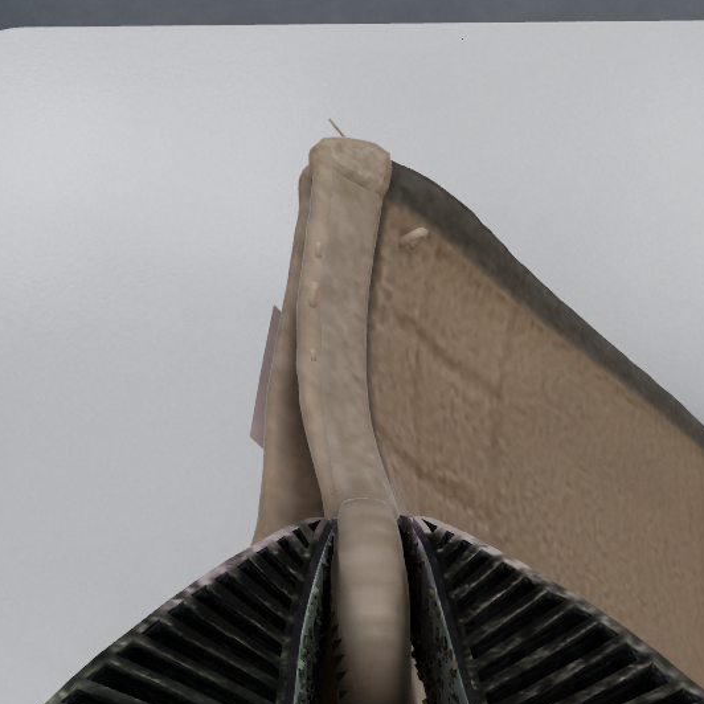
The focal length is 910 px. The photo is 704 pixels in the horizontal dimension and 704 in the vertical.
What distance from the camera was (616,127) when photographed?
0.41m

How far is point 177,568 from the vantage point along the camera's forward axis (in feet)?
1.08

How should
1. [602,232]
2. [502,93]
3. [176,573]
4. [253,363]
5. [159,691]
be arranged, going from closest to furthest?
[159,691]
[176,573]
[253,363]
[602,232]
[502,93]

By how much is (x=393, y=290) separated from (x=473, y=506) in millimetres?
53

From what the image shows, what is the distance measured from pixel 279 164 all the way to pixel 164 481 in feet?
0.48

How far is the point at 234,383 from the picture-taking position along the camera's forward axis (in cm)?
35.7

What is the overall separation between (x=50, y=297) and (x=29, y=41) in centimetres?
13.8

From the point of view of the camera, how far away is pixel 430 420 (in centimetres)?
19.9

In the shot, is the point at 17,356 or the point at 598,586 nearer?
the point at 598,586

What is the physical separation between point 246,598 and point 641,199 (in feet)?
1.06

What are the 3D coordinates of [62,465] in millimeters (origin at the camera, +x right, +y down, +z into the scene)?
(-110, 43, 343)

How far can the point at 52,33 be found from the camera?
42.5cm

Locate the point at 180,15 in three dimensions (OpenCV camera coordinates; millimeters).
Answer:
(-281, -552, 1475)

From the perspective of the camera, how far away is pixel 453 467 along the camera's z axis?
0.667 feet

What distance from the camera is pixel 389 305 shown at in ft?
0.62

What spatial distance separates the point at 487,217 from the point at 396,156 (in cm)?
4.9

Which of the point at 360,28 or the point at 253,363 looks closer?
the point at 253,363

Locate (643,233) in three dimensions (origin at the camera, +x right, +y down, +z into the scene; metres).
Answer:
(0.121, -0.049, 0.384)

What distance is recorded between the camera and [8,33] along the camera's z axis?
1.393 feet

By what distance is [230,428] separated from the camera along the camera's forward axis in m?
0.35

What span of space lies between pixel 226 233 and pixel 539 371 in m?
0.18

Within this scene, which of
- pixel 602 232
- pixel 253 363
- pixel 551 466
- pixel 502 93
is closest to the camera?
pixel 551 466
